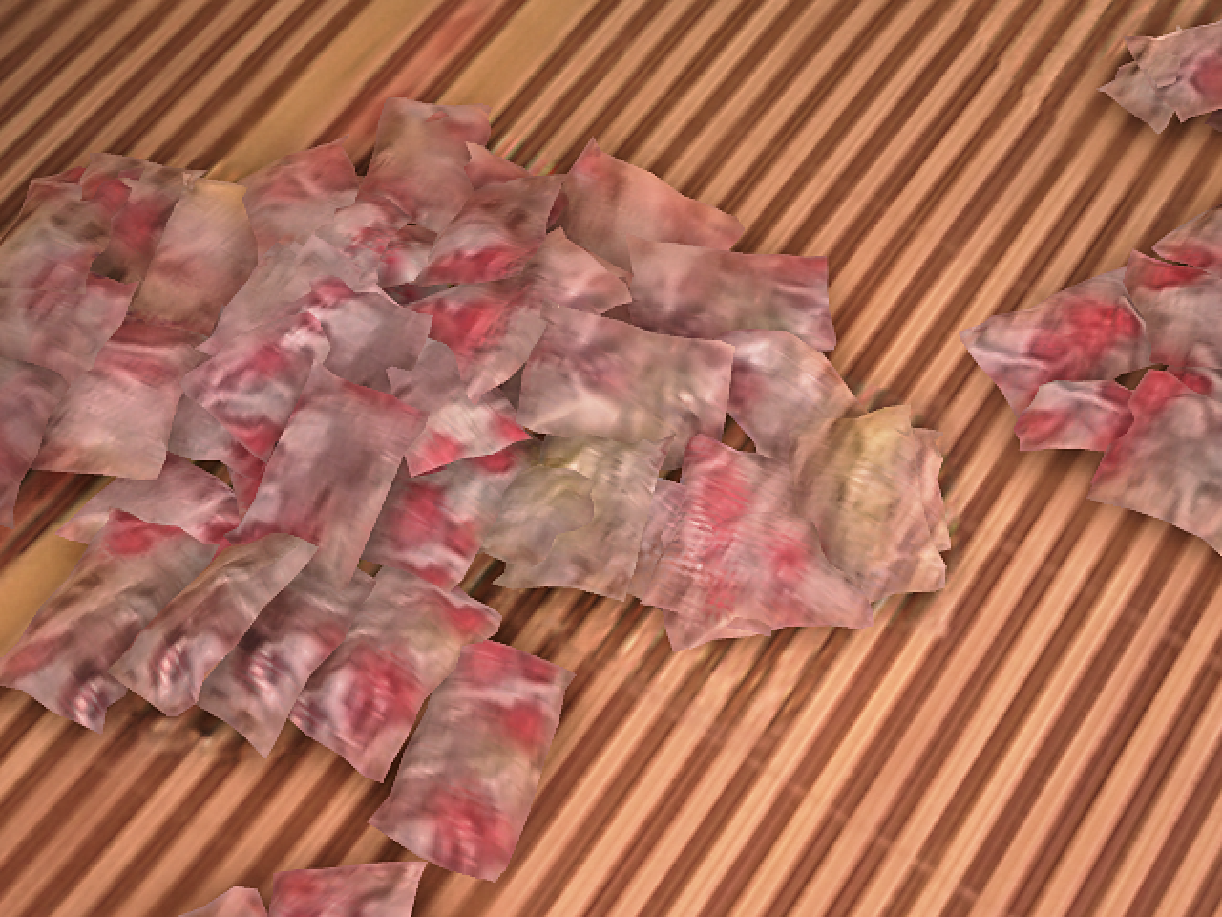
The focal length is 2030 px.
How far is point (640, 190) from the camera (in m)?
0.465
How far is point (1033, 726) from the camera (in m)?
0.407
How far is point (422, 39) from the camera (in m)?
0.496
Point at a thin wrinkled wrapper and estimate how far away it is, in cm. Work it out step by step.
Pixel: (619, 373)
Edges: (525, 364), (725, 413)
Apparent size = √((725 − 525)² + (413 − 364)²) = 206 px
Real size ≈ 4.4 cm
Distance = focal length × real size ÷ apparent size = 2030 × 4.4 ÷ 206 = 43.4 cm
